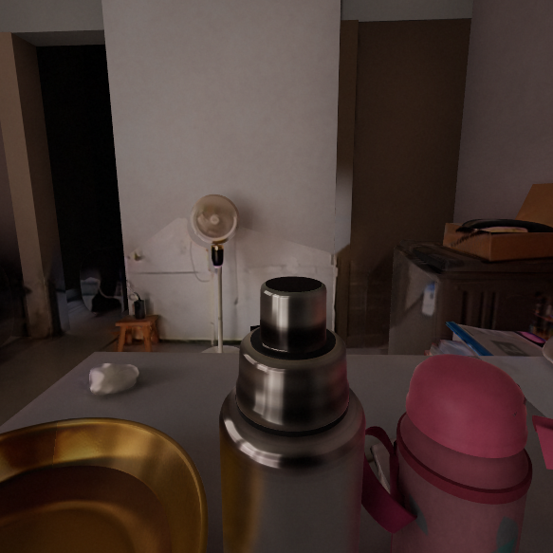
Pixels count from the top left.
Which would the camera see as farther away: the crumpled white tissue at 99,384 or the point at 354,468?
the crumpled white tissue at 99,384
dist the silver thermos at 290,513 to the crumpled white tissue at 99,384?
roughly 49.3 centimeters
Distance from camera: which is greater, the point at 209,436 or the point at 308,366?
the point at 209,436
Estimate how far from the lens the point at 322,331 is.
roughly 18.4 centimeters
Let me know the depth of the silver thermos at 290,513.
roughly 17.3 centimeters
